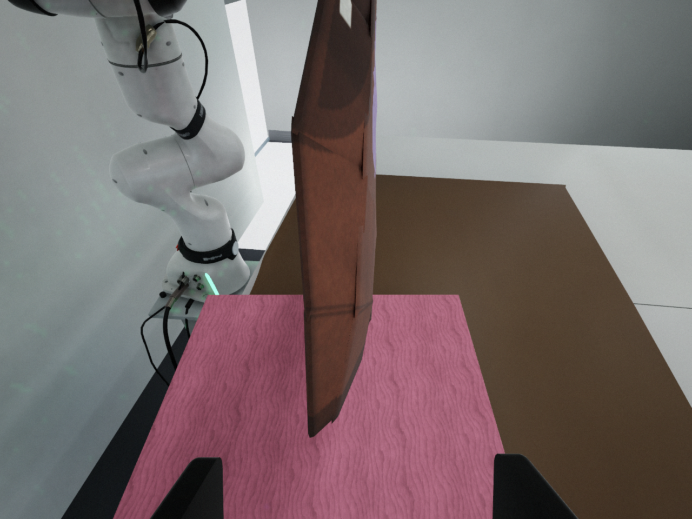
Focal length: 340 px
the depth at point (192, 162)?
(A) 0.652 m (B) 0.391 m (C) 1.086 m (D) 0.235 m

A

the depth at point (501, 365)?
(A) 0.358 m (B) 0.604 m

B

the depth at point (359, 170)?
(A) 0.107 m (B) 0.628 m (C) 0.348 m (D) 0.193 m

D

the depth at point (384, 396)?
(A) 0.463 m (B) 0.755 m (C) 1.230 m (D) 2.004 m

A

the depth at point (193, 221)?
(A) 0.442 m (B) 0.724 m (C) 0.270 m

B

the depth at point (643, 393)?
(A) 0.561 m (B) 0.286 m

A

